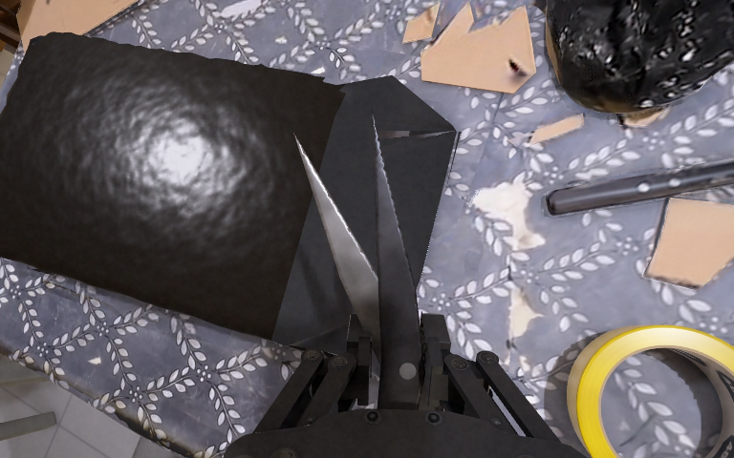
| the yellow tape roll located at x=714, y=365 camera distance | 26 cm |
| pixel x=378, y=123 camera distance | 31 cm |
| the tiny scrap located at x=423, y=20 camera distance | 41 cm |
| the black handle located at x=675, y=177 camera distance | 31 cm |
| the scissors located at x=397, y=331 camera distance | 16 cm |
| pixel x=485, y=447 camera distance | 11 cm |
